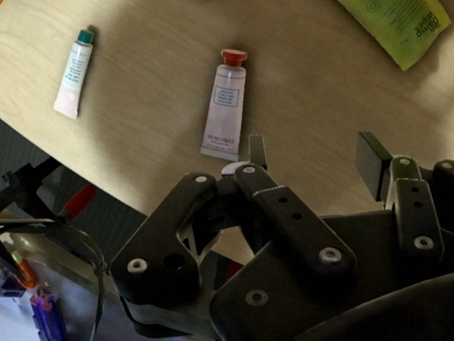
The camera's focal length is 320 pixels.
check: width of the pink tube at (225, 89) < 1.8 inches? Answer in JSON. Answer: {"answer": true}
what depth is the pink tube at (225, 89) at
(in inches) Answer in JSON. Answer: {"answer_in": 8.5}
